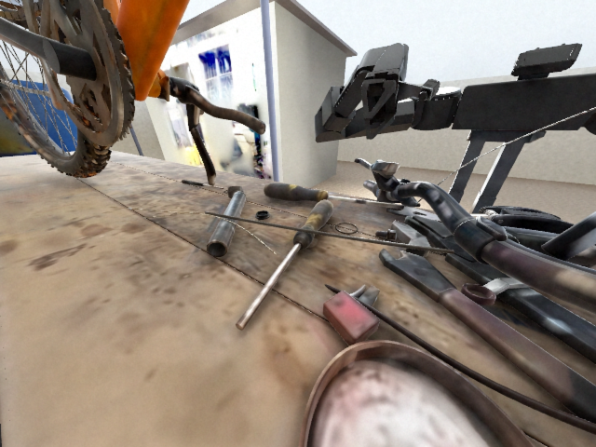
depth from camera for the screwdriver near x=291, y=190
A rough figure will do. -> The screwdriver near x=291, y=190 sits about 35 cm away.
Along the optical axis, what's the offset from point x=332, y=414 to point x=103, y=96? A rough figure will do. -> 15 cm behind.
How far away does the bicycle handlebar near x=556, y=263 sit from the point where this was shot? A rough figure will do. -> About 12 cm from the camera.
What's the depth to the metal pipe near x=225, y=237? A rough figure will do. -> About 22 cm from the camera.
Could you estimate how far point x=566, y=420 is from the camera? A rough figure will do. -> 9 cm or so.
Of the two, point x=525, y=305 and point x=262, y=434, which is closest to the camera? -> Point x=262, y=434 sits closer.
